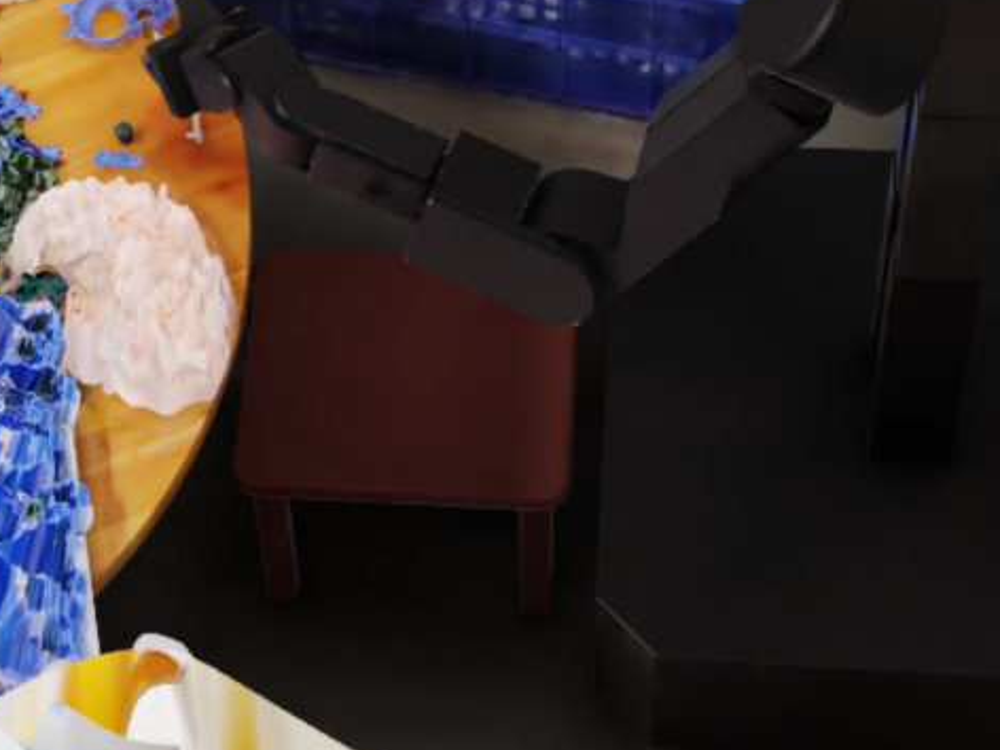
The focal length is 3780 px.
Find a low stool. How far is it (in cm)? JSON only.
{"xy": [367, 395], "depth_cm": 383.4}
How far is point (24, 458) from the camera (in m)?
3.23
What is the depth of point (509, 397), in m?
3.81
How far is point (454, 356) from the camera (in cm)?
384.5
